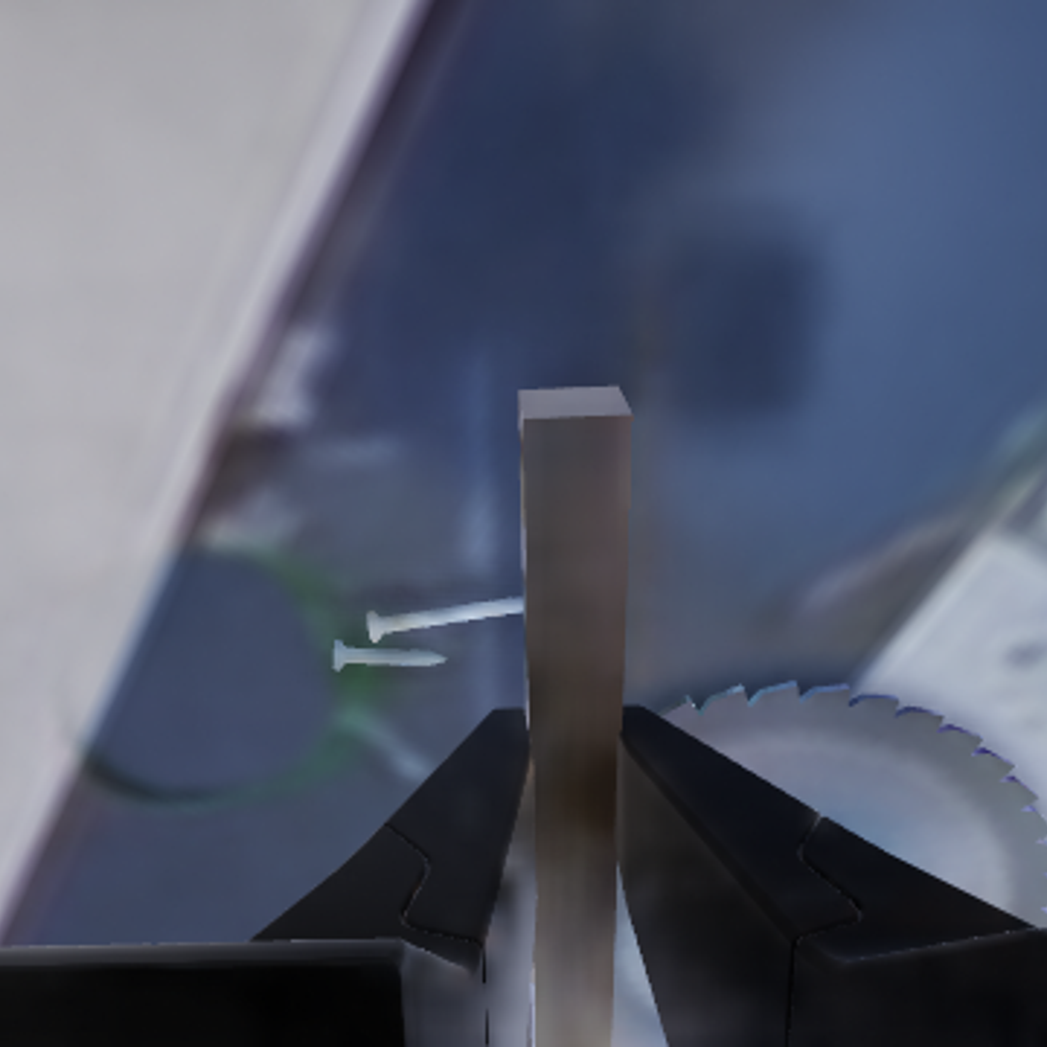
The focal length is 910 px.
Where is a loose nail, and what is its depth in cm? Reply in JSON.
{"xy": [396, 623], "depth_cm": 15.5}
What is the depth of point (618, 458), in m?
0.083
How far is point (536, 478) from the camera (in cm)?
8.4
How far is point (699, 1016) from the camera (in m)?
0.074
